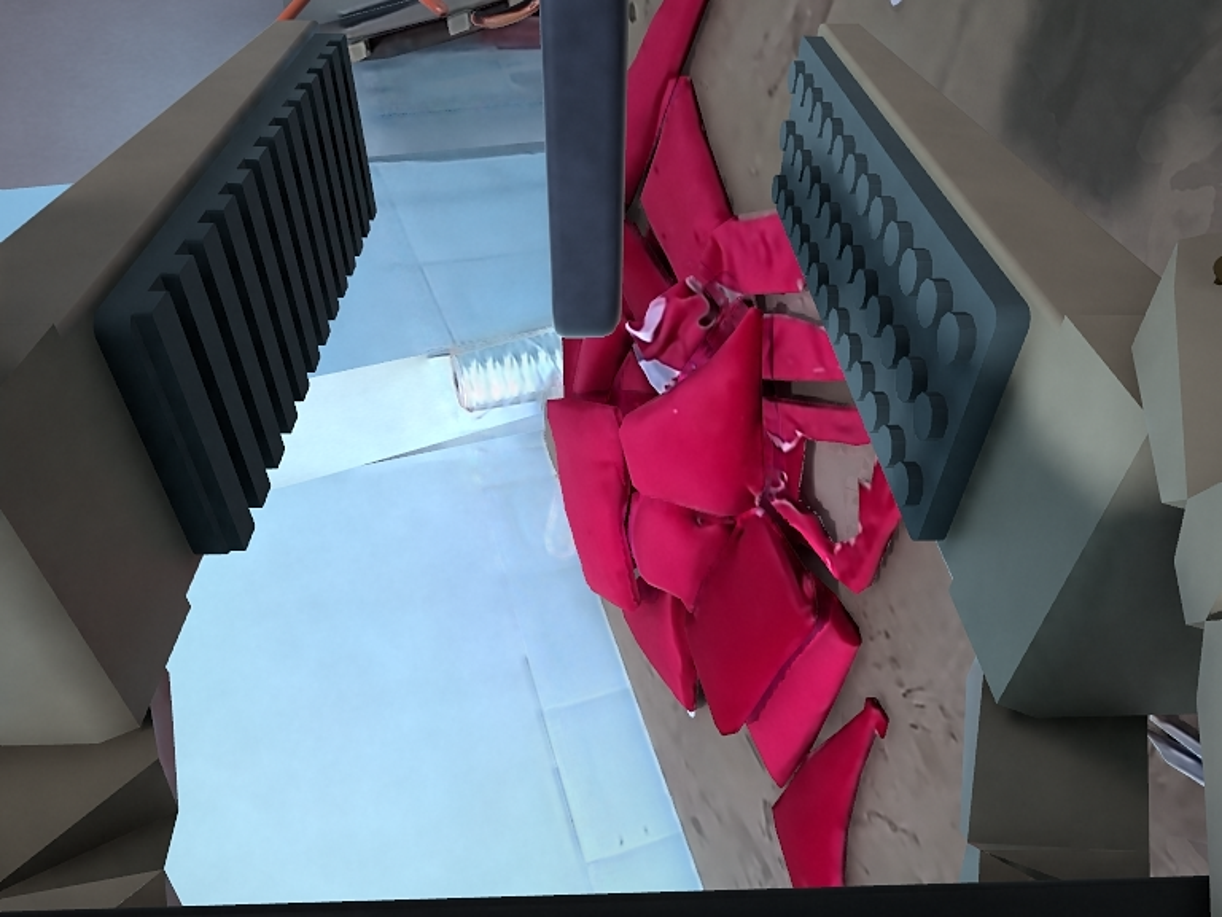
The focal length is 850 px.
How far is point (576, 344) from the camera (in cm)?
98.0
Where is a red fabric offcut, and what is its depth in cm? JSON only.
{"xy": [853, 565], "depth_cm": 57.9}
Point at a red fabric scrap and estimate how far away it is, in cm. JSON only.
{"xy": [772, 586], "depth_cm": 62.0}
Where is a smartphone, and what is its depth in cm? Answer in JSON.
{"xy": [579, 136], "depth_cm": 13.2}
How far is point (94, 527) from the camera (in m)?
0.046
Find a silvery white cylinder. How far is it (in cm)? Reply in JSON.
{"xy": [514, 378], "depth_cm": 113.2}
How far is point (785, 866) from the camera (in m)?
0.812
